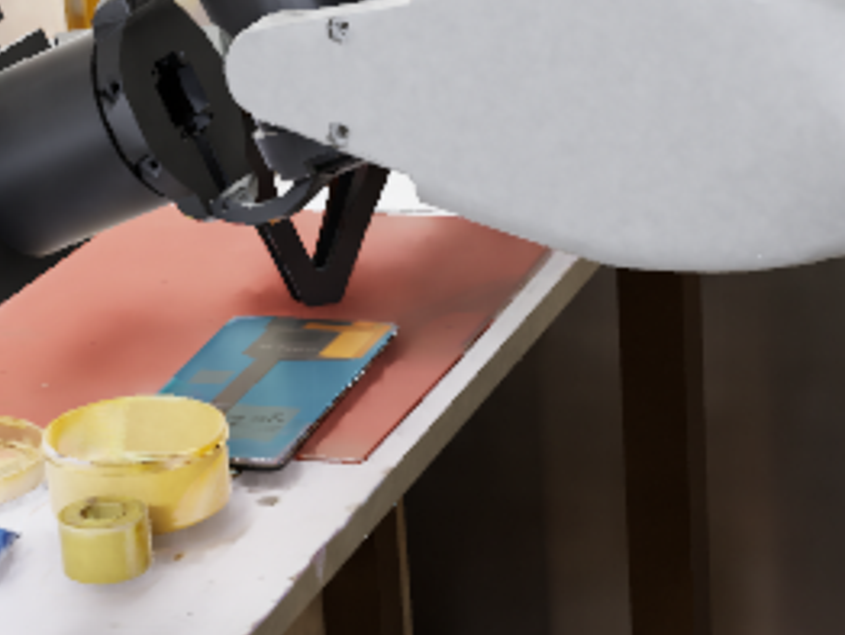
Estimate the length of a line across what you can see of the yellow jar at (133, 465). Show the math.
Actual size ≈ 6.1 cm
Edges: (45, 465), (228, 465)
Size in pixels = 228 - 45 = 183 px
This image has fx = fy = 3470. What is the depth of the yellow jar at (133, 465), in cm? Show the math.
Distance = focal length · actual size / size in pixels = 3470 · 6.1 / 183 = 115.7 cm
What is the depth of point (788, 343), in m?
2.24
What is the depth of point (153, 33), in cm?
102.6
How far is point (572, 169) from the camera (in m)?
0.94
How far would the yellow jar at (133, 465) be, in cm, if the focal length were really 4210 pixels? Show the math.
Distance = focal length · actual size / size in pixels = 4210 · 6.1 / 183 = 140.3 cm
